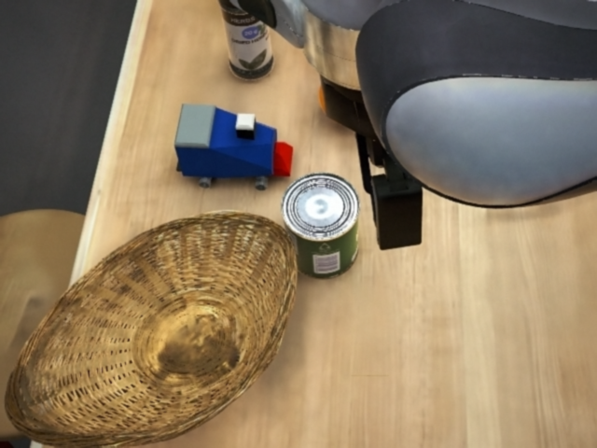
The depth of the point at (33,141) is 82.4 inches.
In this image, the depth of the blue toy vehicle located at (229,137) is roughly 28.7 inches.
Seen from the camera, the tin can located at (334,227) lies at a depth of 25.9 inches.
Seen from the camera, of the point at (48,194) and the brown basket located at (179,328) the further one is the point at (48,194).
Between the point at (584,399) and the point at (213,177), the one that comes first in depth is the point at (584,399).
